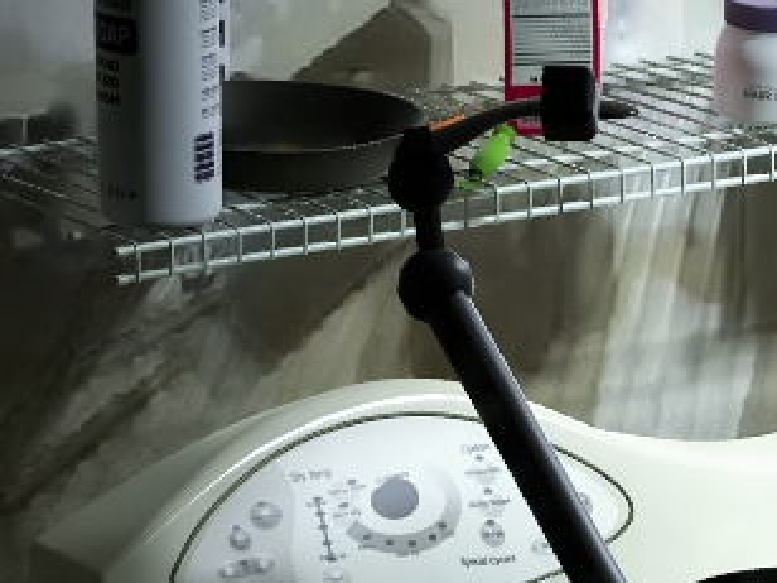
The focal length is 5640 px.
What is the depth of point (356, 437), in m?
3.805
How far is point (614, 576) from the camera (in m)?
2.656
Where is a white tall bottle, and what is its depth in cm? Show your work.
Location: (175, 114)
Edge pixels: (96, 115), (219, 113)
Size in the image = √((219 - 96)² + (115 - 113)²) = 123 px
Physical size ≈ 7.9 cm
Distance = focal length · physical size / size in the image = 5640 · 7.9 / 123 = 362.2 cm
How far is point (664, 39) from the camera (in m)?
4.239
